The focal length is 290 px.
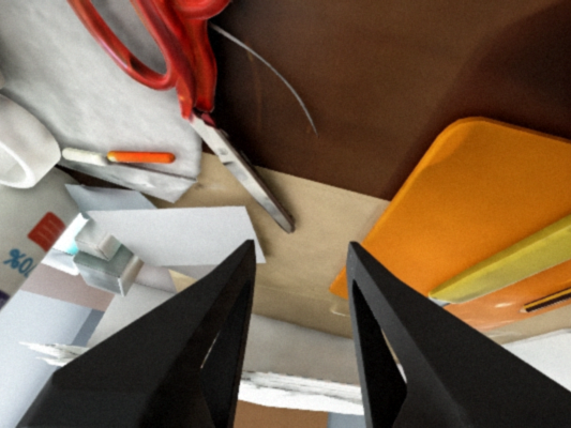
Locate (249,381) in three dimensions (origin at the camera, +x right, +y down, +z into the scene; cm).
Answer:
(-3.9, 18.2, 31.5)

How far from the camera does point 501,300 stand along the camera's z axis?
0.244 meters

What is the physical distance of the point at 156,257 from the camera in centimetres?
26.3

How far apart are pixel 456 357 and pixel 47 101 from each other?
22.5 cm

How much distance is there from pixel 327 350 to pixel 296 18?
40.4cm

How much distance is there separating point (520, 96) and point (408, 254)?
0.411ft

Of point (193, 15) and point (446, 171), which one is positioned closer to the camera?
point (193, 15)

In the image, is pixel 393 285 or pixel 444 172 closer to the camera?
pixel 393 285

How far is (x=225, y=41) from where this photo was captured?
0.416 ft

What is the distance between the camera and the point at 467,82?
0.121m

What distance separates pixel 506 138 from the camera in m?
0.131

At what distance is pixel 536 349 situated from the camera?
30.7cm

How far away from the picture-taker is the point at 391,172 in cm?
16.6

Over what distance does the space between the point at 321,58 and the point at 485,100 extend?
0.238 ft

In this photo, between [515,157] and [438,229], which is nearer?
[515,157]

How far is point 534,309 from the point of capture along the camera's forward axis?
9.18 inches

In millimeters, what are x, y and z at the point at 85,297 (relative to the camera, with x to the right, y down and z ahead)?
(-390, 163, 562)
